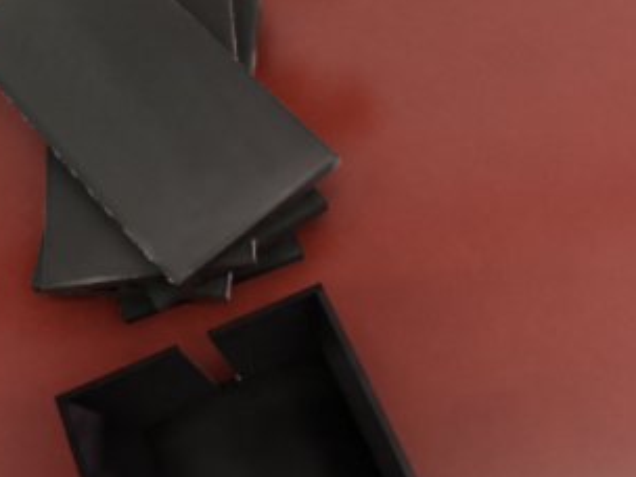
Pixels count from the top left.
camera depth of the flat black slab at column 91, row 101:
25.8 centimeters.
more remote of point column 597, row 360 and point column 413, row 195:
Point column 413, row 195.
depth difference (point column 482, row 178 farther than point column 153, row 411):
7.0 centimeters.
